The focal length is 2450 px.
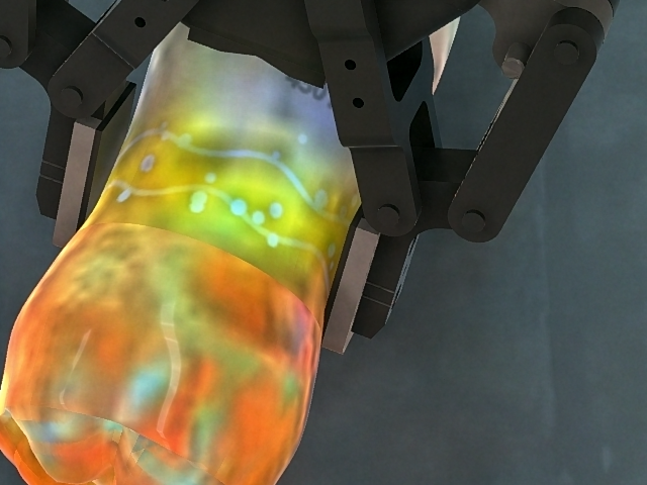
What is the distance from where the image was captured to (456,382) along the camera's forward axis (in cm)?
59.3

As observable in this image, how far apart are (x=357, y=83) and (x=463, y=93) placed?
0.404 feet

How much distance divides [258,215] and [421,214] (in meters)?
0.04

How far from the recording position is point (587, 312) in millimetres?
603

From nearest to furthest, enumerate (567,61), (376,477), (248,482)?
(567,61), (248,482), (376,477)

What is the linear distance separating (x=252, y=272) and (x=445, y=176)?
46mm

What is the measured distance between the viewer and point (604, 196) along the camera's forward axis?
0.62 meters

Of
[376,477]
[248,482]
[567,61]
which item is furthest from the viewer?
[376,477]

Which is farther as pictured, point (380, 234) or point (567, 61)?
point (380, 234)

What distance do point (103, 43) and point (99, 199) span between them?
4.3 centimetres

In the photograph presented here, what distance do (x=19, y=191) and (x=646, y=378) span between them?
0.529 feet

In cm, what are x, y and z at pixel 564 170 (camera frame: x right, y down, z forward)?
(6.1, -1.8, 61.9)

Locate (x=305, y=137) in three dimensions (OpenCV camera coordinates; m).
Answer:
(-0.004, -0.023, 0.542)

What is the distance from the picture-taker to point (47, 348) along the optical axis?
0.52 meters

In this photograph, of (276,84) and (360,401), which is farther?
(360,401)

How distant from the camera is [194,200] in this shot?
1.747ft

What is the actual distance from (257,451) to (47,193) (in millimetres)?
82

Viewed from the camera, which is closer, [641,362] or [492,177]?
[492,177]

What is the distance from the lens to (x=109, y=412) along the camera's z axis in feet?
1.68

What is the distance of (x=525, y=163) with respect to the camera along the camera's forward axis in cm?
51.2

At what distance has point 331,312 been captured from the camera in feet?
1.80

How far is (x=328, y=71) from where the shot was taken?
1.665ft

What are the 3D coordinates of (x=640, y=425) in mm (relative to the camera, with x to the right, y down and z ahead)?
(76, 44, 591)
